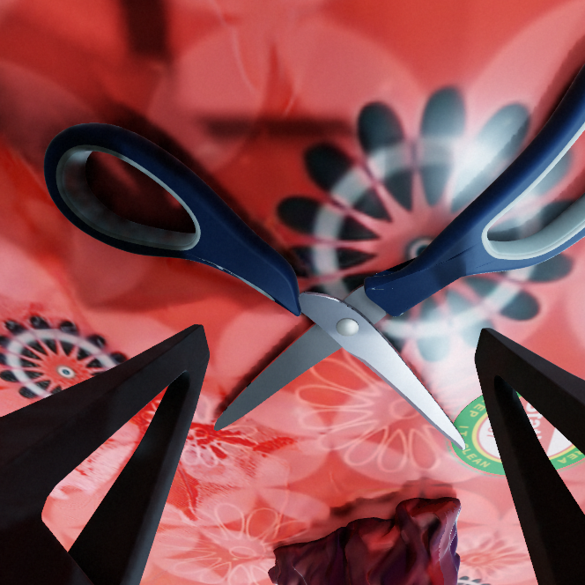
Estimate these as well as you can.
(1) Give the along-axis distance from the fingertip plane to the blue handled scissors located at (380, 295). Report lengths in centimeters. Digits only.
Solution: 1.2
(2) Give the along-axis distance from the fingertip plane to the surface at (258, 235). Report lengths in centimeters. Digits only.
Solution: 2.0
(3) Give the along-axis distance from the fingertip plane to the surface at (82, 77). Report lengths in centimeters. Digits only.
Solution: 2.3
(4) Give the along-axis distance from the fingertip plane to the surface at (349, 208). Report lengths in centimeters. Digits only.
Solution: 2.2
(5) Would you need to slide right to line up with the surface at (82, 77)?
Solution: no
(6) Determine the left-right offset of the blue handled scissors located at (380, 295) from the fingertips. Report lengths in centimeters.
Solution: right: 1.3
